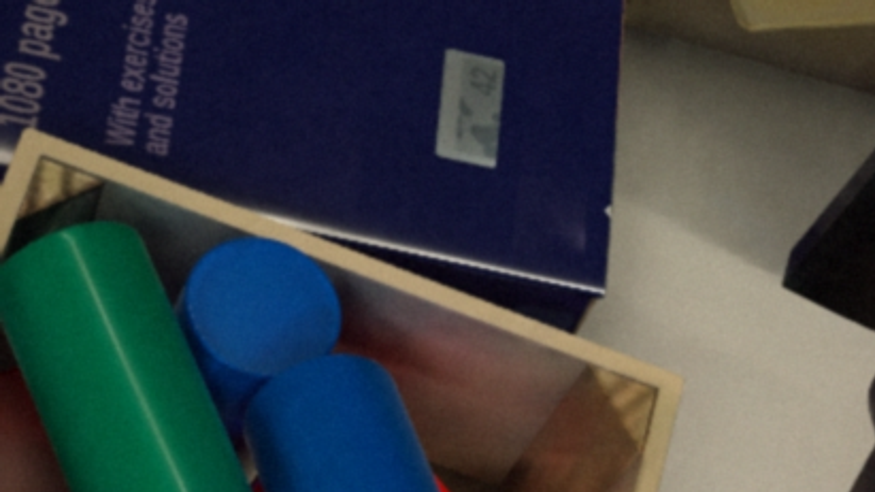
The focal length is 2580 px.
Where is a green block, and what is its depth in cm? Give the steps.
Pixel: (88, 297)
Edge pixels: (49, 438), (200, 375)
Span in the image = sqrt((200 - 49)^2 + (438 - 375)^2) = 164 px
True span ≈ 2.8 cm
Depth = focal length * true span / span in the image = 2580 * 2.8 / 164 = 44.0 cm
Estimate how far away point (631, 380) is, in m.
0.49
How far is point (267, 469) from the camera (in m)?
0.46
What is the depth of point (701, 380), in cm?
56.8
